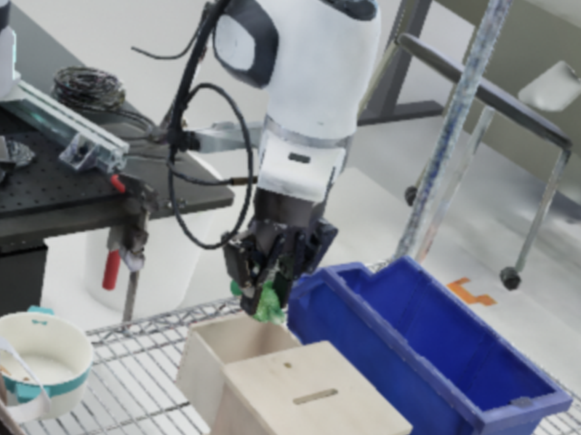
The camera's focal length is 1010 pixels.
Q: Which is at less depth: the surface at column 252, row 279 or the surface at column 144, row 314?
A: the surface at column 252, row 279
Q: Give the depth of the surface at column 2, row 224 relative to the camera.
A: about 1.31 m
Q: The surface at column 144, row 314 to the surface at column 12, row 61, how far?
A: about 1.06 m
